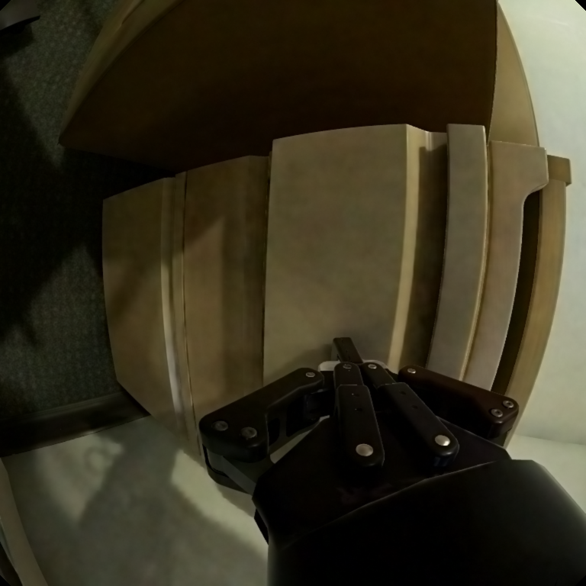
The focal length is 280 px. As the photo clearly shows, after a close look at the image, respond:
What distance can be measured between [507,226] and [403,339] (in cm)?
9.1

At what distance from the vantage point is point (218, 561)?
0.788 feet

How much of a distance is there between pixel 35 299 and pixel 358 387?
2.111 ft

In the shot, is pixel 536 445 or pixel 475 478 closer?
pixel 475 478

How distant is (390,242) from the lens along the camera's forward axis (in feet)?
0.480

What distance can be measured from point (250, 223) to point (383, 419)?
193 millimetres

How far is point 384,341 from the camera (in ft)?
0.512

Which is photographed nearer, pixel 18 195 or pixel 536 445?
pixel 18 195

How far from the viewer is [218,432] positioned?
7.7 centimetres

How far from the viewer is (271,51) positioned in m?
0.179

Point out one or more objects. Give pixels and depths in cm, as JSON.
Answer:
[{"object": "drawer", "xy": [152, 323], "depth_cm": 35.9}]

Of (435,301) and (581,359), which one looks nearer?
(435,301)

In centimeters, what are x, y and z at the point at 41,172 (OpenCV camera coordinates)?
(-51.4, -24.7, 37.0)

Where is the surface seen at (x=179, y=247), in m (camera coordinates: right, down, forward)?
(-0.127, -0.051, 0.295)

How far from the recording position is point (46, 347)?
43.9cm

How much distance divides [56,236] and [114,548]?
576 millimetres

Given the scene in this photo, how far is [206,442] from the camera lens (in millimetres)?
78

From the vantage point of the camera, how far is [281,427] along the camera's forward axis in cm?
10.1
